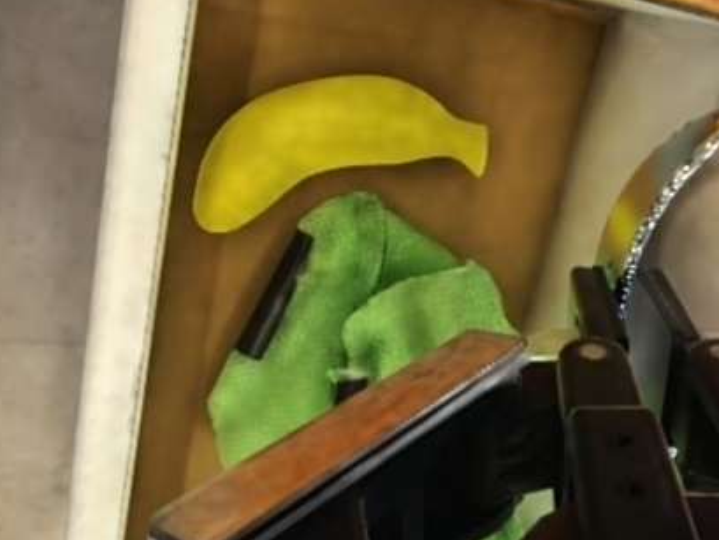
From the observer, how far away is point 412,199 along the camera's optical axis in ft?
0.925

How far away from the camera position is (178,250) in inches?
10.85

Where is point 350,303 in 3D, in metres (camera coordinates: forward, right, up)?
(0.291, 0.000, -0.011)

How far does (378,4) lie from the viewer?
25.0cm

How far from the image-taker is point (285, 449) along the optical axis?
3.76 inches

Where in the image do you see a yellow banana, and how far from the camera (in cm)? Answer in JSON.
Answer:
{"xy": [389, 131], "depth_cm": 24.0}

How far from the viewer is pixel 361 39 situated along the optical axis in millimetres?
254

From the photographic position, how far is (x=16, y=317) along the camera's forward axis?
0.788m

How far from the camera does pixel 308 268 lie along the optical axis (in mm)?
270

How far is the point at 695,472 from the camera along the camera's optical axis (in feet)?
0.395
